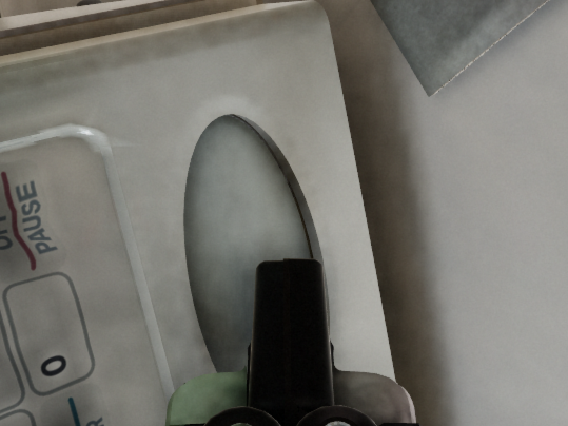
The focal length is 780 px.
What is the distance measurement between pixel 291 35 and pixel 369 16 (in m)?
0.031

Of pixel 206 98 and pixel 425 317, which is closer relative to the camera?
pixel 206 98

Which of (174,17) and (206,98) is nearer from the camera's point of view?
(206,98)

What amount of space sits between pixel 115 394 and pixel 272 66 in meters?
0.065

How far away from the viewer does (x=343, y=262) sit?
15.5 centimetres

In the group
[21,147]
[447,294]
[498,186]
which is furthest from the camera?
[447,294]

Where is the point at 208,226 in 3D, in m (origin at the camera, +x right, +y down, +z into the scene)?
(-0.014, 0.002, 0.143)

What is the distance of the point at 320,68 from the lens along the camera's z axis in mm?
149

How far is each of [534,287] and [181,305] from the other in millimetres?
67

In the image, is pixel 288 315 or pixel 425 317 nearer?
pixel 288 315

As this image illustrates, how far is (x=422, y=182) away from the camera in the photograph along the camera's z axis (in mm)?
170

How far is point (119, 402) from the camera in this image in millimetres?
135

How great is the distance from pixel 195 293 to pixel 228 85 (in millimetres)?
38

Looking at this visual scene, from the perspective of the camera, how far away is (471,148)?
153 millimetres

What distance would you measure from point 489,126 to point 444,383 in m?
0.069

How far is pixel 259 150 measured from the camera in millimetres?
148

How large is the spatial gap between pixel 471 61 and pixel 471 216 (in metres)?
0.033

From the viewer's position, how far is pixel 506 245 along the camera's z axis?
15.3cm

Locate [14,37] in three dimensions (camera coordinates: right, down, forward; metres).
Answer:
(-0.051, -0.033, 0.147)

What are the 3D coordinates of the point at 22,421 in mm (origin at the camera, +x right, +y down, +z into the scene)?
(-43, 34, 127)

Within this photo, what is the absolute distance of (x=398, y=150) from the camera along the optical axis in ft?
0.569

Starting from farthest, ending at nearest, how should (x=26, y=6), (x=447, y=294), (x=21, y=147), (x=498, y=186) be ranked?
(x=26, y=6)
(x=447, y=294)
(x=498, y=186)
(x=21, y=147)

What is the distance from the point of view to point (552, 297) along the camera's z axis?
0.146 m
